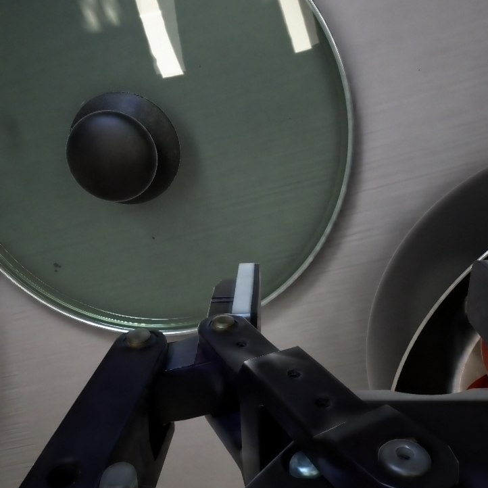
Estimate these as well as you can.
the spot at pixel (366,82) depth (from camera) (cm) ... 28
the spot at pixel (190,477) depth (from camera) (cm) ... 38
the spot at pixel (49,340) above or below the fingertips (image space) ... below
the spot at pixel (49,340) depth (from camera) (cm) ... 35
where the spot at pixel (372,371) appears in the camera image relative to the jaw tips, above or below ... below
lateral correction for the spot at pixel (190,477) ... left
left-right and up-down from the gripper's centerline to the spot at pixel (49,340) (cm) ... left by 18 / down by 12
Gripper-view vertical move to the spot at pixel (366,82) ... up
